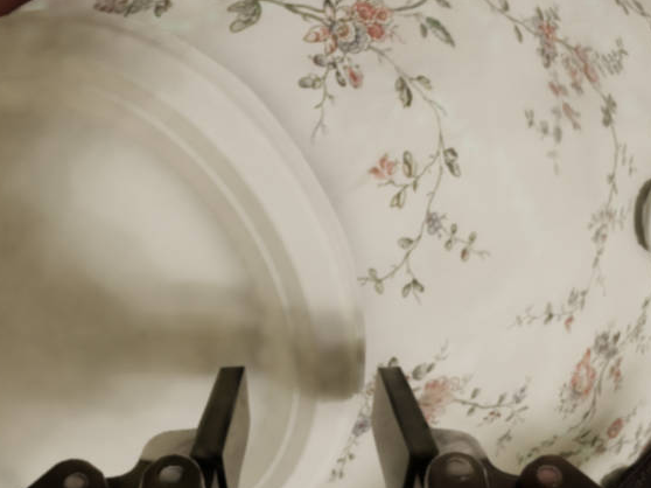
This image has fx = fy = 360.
Operator: If the end effector travels 0.02m straight along where it's pointed, does it stop short of the surface at <384, 319>? True or false?
Robot: True.
Operator: Going 0.09m along the direction the fingers point: short of the surface at <615, 313> still? True or false?
Robot: False.
Operator: Operator question: is the surface at <384, 319> on the right of the gripper? True or false?
Robot: True.
Operator: Is the surface at <615, 313> on the gripper's right or left side?
Robot: Right.
